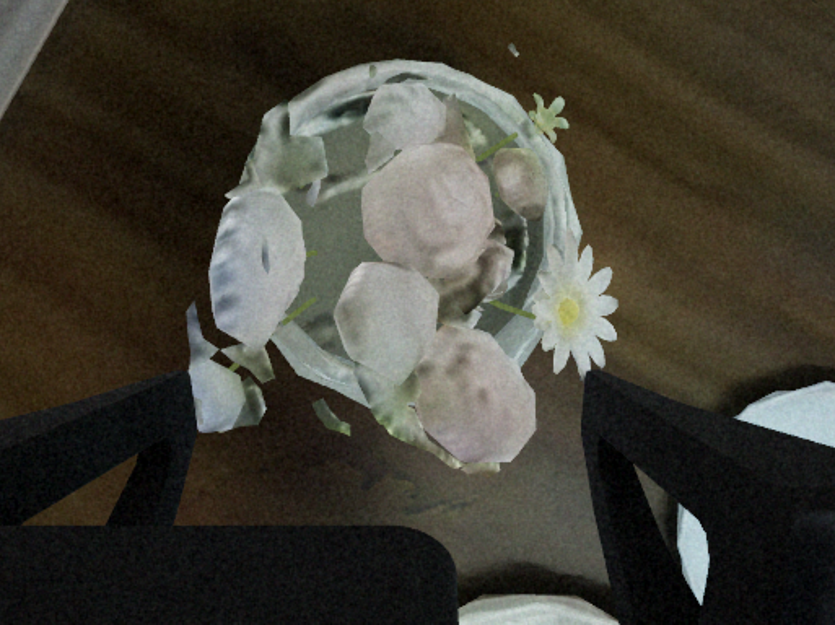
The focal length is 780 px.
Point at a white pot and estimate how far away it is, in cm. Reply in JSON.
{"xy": [461, 222], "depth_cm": 18.0}
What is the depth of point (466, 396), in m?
0.174
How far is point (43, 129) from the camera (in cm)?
29.5
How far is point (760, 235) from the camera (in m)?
0.294
